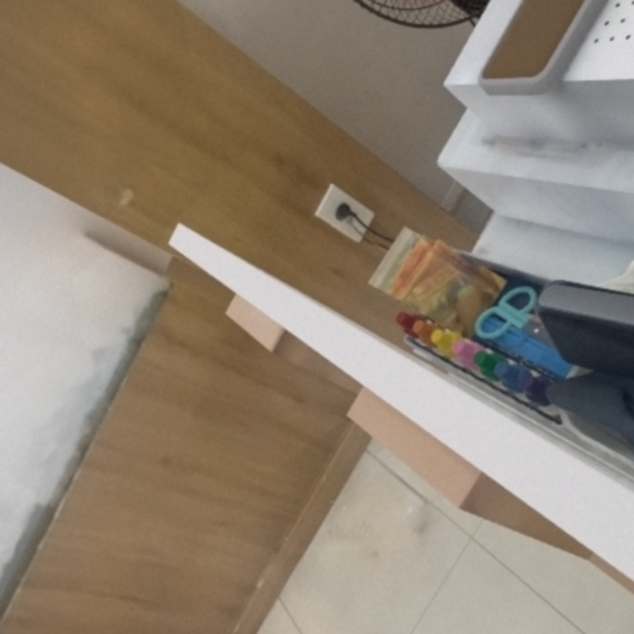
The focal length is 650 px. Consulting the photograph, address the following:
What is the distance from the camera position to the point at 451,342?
0.46 metres

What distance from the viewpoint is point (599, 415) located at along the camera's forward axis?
33.9 centimetres

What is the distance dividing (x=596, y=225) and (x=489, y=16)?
154 mm

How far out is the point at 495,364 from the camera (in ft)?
1.39

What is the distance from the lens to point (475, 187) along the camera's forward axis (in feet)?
1.75

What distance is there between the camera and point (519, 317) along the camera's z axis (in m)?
0.47

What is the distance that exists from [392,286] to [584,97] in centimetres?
21.0

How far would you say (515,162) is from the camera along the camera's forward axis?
460 mm

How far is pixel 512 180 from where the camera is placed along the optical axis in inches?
18.42

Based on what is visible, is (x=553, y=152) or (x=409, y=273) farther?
(x=409, y=273)

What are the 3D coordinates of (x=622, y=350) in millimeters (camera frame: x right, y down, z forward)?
(154, 18, 326)

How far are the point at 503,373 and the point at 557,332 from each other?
0.192 ft

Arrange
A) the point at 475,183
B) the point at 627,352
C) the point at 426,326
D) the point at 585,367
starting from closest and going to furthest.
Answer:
1. the point at 627,352
2. the point at 585,367
3. the point at 426,326
4. the point at 475,183

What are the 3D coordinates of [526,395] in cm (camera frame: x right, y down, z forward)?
(13.0, 4.9, 39.5)

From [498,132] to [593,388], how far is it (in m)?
0.21

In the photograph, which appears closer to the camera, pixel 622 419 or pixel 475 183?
pixel 622 419

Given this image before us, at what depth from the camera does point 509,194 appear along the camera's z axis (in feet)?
1.65
